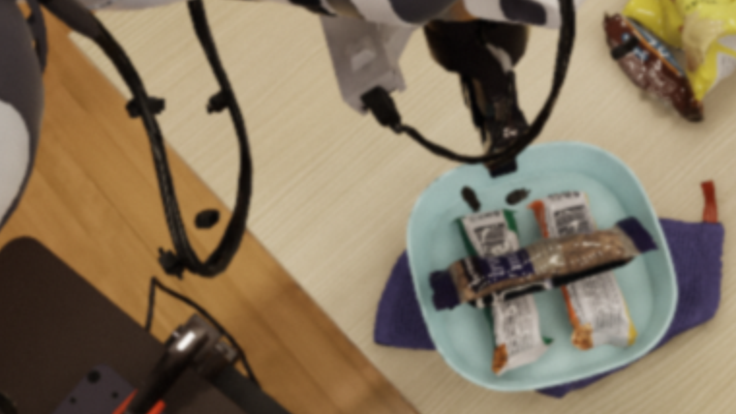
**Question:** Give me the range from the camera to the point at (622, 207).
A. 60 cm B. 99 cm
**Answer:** B

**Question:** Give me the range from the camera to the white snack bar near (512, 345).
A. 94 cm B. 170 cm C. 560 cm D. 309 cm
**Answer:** A

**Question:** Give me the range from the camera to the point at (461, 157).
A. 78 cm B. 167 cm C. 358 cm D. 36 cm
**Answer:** A

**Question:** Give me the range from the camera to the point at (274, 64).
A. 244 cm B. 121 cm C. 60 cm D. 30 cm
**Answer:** B

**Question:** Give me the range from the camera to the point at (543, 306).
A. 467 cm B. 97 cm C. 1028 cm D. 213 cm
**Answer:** B

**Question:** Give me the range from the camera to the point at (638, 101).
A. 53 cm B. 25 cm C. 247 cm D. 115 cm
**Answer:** D

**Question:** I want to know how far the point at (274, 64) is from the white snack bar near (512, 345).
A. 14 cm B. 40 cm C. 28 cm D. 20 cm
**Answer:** B

